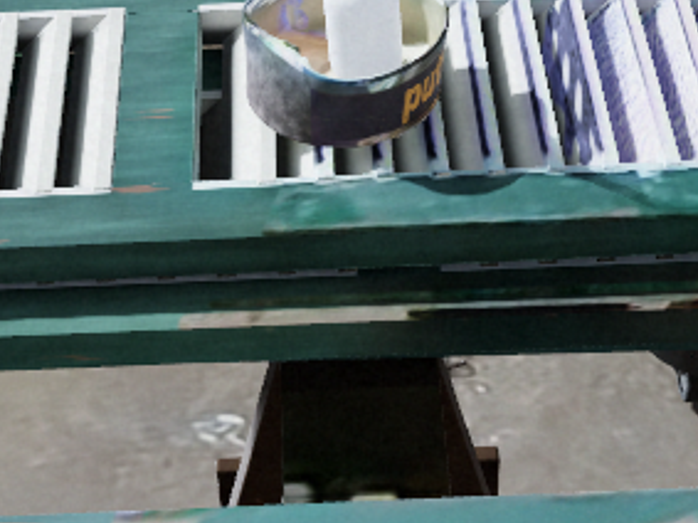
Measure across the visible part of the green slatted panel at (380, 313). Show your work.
Real size ~ 6.5 cm
Edge pixels: (378, 266), (382, 354)
Apparent size = sqrt((382 - 378)**2 + (354 - 266)**2) = 88 px
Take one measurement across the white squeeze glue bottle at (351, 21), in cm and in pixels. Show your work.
Real size ~ 5.5 cm
Edge pixels: (325, 24), (399, 18)
Apparent size = sqrt((399 - 325)**2 + (24 - 18)**2) = 74 px
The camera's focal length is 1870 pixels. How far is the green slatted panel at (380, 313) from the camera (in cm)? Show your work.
Depth = focal length * real size / apparent size = 1870 * 6.5 / 88 = 138.1 cm
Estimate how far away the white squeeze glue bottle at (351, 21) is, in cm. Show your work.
Depth = focal length * real size / apparent size = 1870 * 5.5 / 74 = 139.0 cm
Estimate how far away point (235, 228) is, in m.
1.328
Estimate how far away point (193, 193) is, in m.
1.354
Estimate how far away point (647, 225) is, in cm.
133.0
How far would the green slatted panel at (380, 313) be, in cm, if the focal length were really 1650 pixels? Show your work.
Depth = focal length * real size / apparent size = 1650 * 6.5 / 88 = 121.9 cm
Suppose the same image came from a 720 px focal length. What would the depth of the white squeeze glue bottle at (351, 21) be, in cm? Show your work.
Depth = focal length * real size / apparent size = 720 * 5.5 / 74 = 53.5 cm
